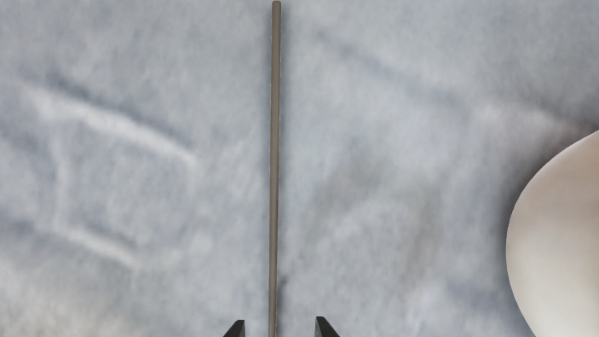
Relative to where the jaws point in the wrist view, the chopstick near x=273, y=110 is 0.081 m up.
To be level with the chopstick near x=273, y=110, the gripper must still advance 0.080 m.
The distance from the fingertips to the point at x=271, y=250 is 0.057 m.
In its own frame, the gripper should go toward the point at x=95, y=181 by 0.112 m to the left and 0.040 m up.
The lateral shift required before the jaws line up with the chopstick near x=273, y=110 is 0.005 m to the left.
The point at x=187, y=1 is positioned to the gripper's left.
